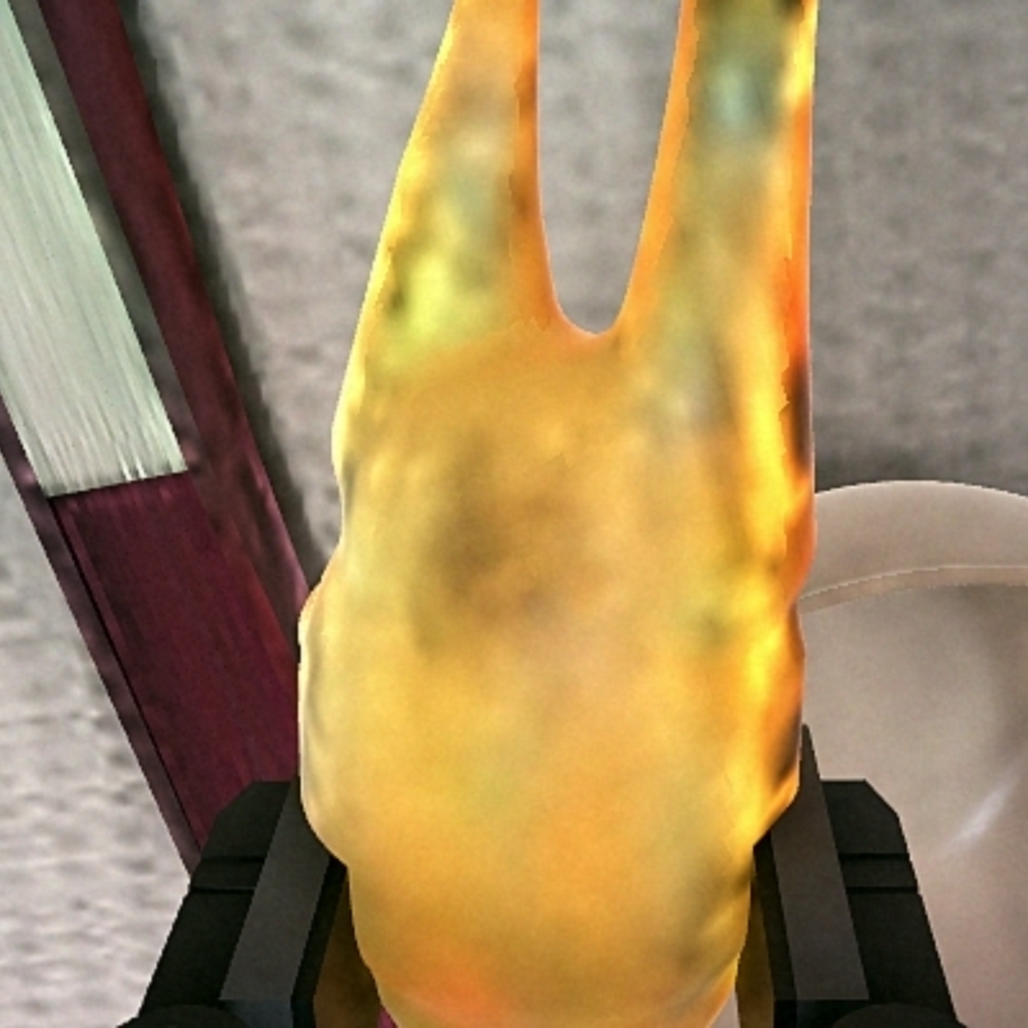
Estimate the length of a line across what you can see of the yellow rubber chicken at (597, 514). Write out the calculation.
Real size: about 3.6 cm
Opposite edges: (342, 514), (814, 514)
Apparent size = 814 - 342 = 472 px
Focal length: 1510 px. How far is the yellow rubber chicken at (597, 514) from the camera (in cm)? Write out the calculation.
Depth = focal length * real size / apparent size = 1510 * 3.6 / 472 = 11.5 cm
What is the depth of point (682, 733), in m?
0.111
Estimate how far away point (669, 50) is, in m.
0.215
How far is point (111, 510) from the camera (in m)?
0.227
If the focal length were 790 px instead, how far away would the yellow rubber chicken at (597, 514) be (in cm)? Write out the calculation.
Depth = focal length * real size / apparent size = 790 * 3.6 / 472 = 6.0 cm
